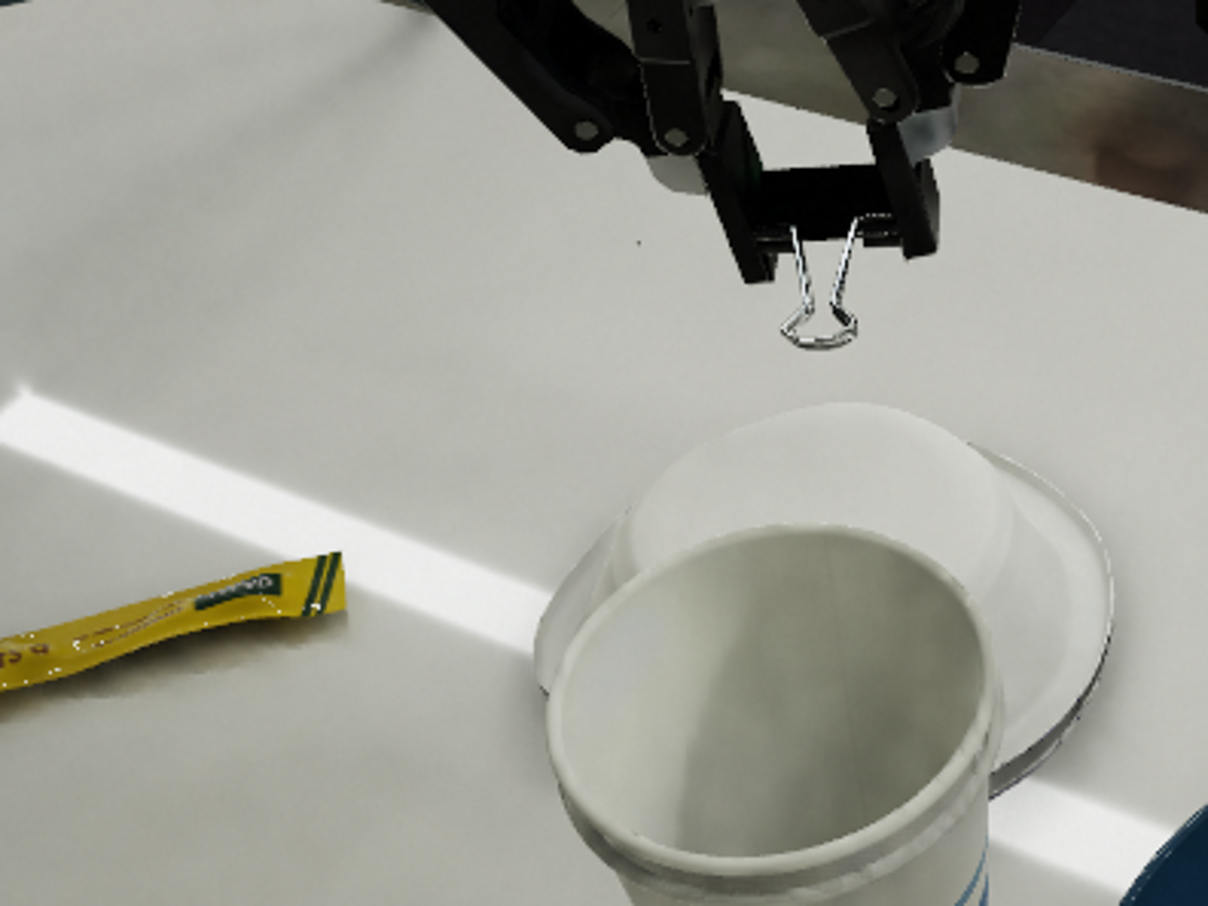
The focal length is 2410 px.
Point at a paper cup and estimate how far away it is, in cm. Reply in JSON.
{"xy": [709, 758], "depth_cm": 52.5}
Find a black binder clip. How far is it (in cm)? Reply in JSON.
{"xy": [800, 196], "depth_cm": 53.4}
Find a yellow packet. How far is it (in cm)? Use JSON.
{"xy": [105, 636], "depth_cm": 67.8}
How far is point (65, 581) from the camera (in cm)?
70.1
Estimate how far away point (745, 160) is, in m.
0.53
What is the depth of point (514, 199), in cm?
80.0
